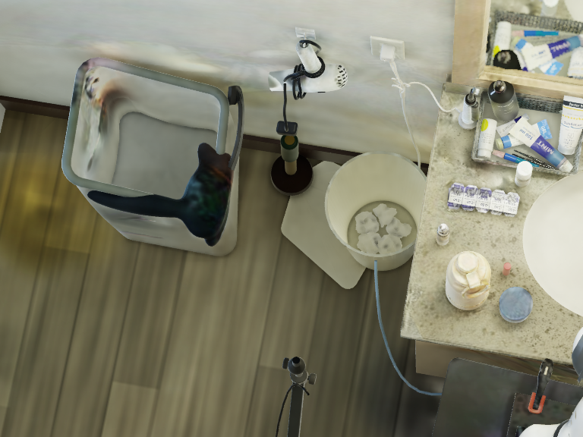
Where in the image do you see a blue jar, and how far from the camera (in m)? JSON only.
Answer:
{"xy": [514, 298], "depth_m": 3.790}

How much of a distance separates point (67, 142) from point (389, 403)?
1134 mm

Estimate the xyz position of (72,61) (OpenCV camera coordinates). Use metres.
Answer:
(-0.526, -0.378, 4.343)

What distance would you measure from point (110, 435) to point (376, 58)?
1387mm

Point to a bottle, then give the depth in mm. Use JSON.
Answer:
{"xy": [500, 102], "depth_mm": 3803}

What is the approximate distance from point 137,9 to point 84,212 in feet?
3.609

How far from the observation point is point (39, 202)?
4.847 m

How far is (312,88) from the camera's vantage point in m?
3.958

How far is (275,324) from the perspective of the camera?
15.524ft

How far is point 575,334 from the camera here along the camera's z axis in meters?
3.820

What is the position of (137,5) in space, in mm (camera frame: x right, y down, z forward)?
(-324, -449, 3818)

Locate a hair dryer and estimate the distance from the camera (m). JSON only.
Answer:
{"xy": [303, 77], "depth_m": 3.954}

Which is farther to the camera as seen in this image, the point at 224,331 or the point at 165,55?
the point at 224,331

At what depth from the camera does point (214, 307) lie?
187.11 inches

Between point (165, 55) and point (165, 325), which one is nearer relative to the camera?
point (165, 55)

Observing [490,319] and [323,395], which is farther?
[323,395]

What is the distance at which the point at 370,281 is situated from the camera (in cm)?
473.9

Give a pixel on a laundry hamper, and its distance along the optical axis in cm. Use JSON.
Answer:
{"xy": [146, 142], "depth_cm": 455.7}

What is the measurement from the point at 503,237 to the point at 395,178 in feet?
2.466

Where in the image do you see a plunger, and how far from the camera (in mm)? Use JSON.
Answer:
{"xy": [299, 178], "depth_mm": 4750}

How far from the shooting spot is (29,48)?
430.7 cm

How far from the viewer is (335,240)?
4767 millimetres
